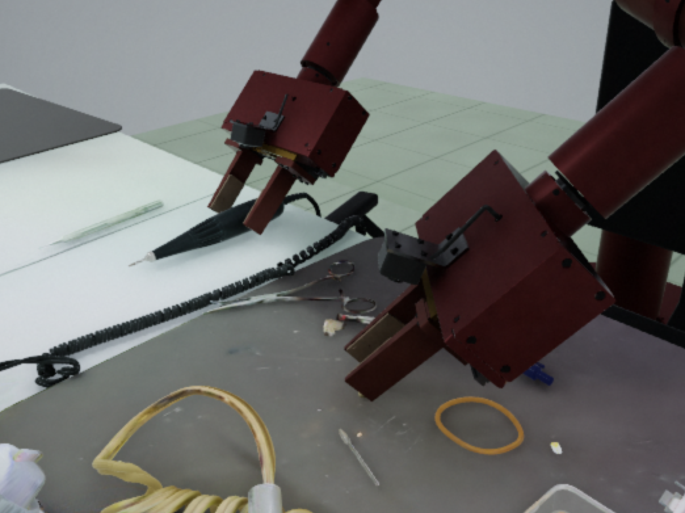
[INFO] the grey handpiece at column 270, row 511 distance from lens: 291 millimetres.
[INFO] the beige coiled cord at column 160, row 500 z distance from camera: 314 millimetres.
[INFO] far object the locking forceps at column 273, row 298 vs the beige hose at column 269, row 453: The locking forceps.
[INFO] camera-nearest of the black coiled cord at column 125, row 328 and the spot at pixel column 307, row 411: The spot at pixel column 307, row 411.
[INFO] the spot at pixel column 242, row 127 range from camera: 605 millimetres.
